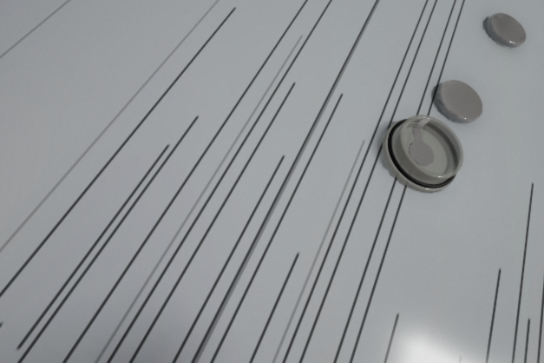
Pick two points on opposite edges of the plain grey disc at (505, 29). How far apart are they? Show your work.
Physical size: about 2.0 cm
Endpoints: (491, 15), (521, 45)
Size in the image = sqrt((521 - 491)^2 + (45 - 15)^2) = 42 px
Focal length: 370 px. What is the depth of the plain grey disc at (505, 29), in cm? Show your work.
Depth = focal length * physical size / size in the image = 370 * 2.0 / 42 = 17.6 cm
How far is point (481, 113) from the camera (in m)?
0.151
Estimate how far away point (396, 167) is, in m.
0.129
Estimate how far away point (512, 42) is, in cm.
17.6
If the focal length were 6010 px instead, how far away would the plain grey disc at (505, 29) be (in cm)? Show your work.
Depth = focal length * physical size / size in the image = 6010 * 2.0 / 42 = 286.2 cm
